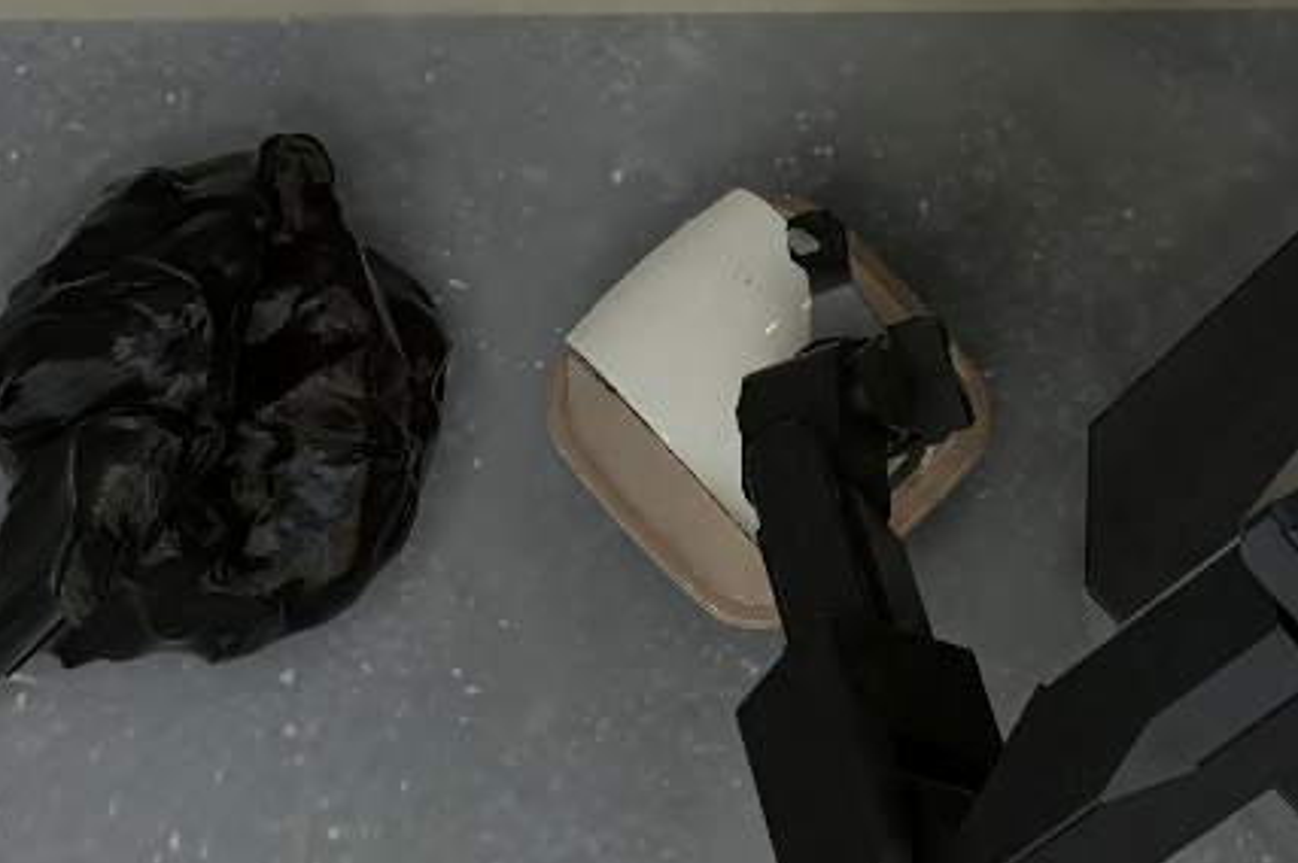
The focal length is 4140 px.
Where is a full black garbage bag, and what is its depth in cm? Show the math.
Position in the image: (238, 484)
Edge pixels: (92, 203), (198, 655)
Apparent size = sqrt((198 - 92)^2 + (655 - 203)^2) = 464 px
Physical size: about 26.5 cm
Depth = focal length * physical size / apparent size = 4140 * 26.5 / 464 = 236.4 cm
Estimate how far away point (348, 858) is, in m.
2.41
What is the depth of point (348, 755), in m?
2.42
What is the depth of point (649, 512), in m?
2.34
